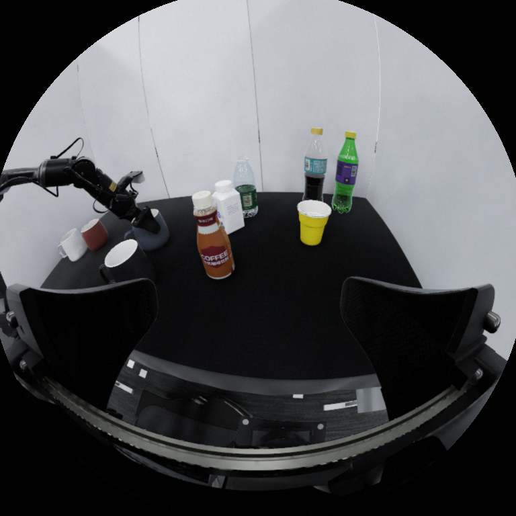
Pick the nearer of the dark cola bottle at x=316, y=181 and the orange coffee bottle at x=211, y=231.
the orange coffee bottle
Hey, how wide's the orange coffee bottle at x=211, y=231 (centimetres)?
~5.0 centimeters
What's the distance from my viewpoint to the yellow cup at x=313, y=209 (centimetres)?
~40.6 centimeters
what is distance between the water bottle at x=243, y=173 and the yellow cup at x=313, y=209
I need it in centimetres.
~19.3 centimeters
